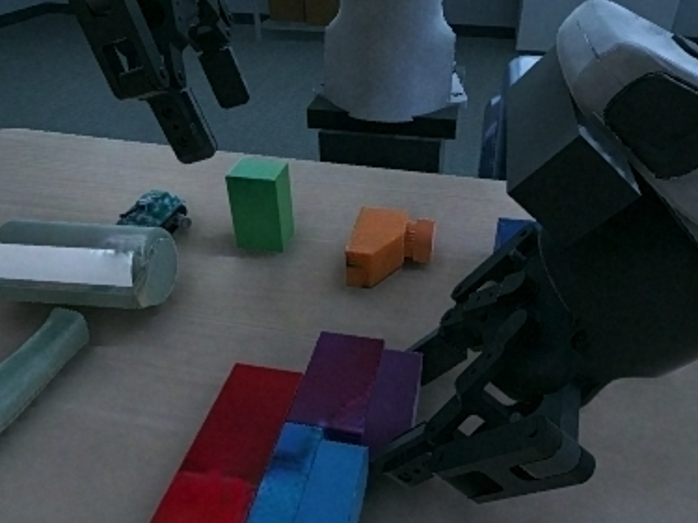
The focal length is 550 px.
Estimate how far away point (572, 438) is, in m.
0.187
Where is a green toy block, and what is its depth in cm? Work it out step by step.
Pixel: (248, 181)
Endpoints: (256, 160), (264, 250)
Size in pixels = √((264 - 256)² + (250 - 160)²) = 90 px
Physical size ≈ 6.9 cm
Distance from the camera = focal length × physical size / size in pixels = 550 × 6.9 / 90 = 42.2 cm
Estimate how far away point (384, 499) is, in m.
0.262
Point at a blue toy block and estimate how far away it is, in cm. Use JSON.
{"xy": [322, 520], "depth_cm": 22.0}
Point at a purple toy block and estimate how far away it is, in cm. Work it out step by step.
Pixel: (341, 393)
Endpoints: (305, 372), (414, 415)
Size in pixels = √((414 - 305)² + (415 - 372)²) = 117 px
Physical size ≈ 6.0 cm
Distance from the camera = focal length × physical size / size in pixels = 550 × 6.0 / 117 = 28.2 cm
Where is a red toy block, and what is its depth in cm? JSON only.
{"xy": [216, 505], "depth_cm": 22.4}
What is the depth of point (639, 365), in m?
0.192
